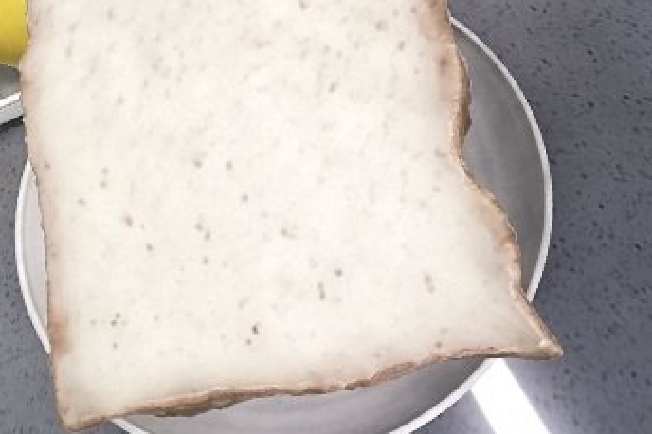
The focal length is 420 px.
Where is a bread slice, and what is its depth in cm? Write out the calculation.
Pixel: (167, 59)
Edge pixels: (26, 146), (469, 77)
Size in the image = √((469 - 26)² + (146 - 77)²) = 448 px
True size ≈ 10.3 cm
Depth = focal length × true size / size in the image = 420 × 10.3 / 448 = 9.7 cm
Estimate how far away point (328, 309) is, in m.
0.087
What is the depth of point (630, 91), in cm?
18.0
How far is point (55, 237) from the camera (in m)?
0.099
